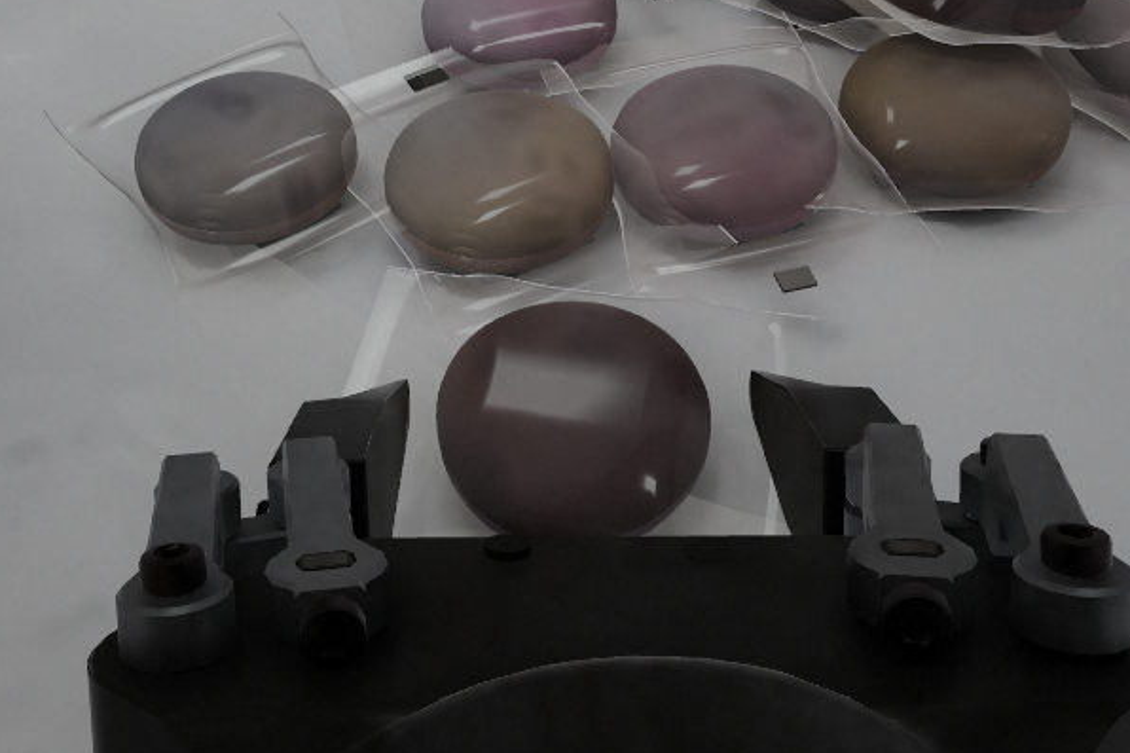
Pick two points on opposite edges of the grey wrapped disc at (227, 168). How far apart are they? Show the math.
Actual span ≈ 4.8 cm
Edges: (140, 212), (356, 104)
Span in pixels = √((356 − 140)² + (212 − 104)²) = 241 px
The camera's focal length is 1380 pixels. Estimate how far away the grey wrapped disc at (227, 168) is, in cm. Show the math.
Depth = focal length × actual span ÷ span in pixels = 1380 × 4.8 ÷ 241 = 27.5 cm
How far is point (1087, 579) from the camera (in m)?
0.115
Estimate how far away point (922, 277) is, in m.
0.267
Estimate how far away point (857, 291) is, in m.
0.265
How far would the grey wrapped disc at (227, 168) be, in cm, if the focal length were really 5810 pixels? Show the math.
Depth = focal length × actual span ÷ span in pixels = 5810 × 4.8 ÷ 241 = 115.7 cm
